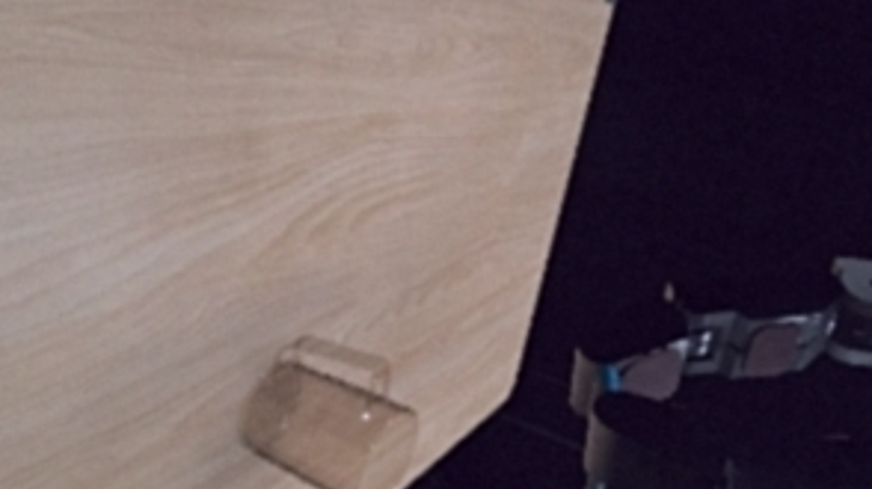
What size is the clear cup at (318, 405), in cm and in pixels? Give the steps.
Physical span ≈ 12.0 cm
Edge pixels: (261, 374), (411, 457)
Apparent span = √((411 - 261)² + (457 - 374)²) = 171 px
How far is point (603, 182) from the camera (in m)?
1.950
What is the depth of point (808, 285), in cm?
36.3
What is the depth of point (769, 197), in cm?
184.4
